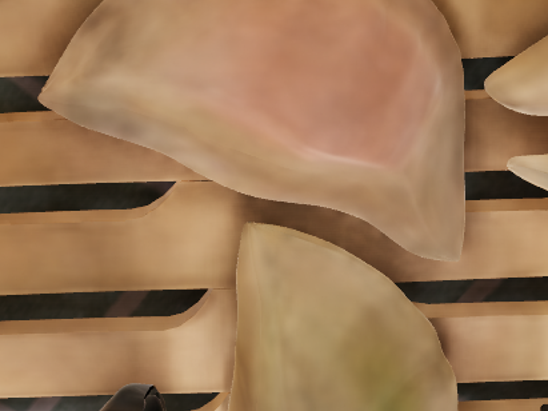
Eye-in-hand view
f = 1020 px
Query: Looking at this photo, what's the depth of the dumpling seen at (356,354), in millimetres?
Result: About 111 millimetres.
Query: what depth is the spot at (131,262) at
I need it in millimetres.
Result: I'd estimate 123 millimetres.
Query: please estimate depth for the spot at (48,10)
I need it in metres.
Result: It's about 0.11 metres away.
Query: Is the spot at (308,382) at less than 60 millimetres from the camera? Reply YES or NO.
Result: NO.
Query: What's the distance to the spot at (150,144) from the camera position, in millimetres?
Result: That's 112 millimetres.
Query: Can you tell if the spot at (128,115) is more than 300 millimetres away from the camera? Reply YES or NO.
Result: NO.
